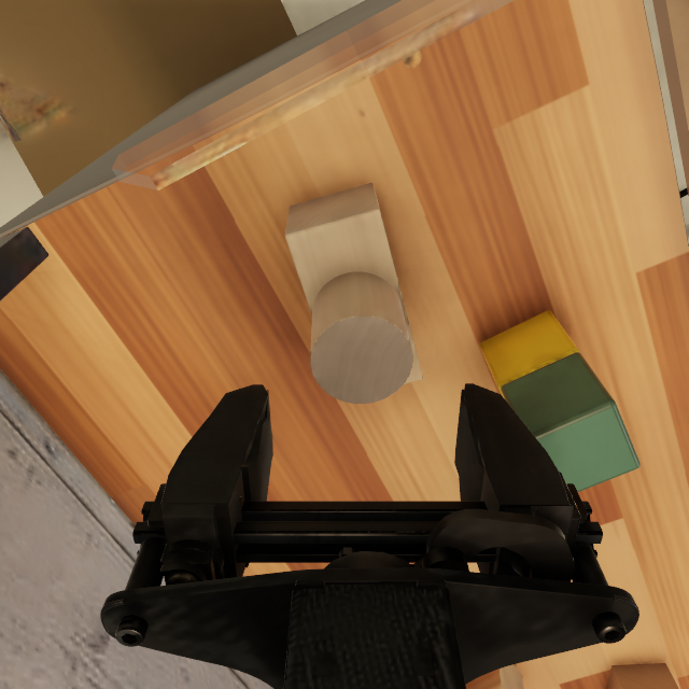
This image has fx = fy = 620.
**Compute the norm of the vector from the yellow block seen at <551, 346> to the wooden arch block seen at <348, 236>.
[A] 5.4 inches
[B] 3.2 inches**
B

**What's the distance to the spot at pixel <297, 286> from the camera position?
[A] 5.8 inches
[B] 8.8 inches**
B

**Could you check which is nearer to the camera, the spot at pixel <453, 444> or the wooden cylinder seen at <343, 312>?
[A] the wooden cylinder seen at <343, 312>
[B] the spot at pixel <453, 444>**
A

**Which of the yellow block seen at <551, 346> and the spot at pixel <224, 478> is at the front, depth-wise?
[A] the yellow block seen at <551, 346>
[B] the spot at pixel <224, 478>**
B

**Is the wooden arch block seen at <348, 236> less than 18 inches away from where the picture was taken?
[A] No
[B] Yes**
B

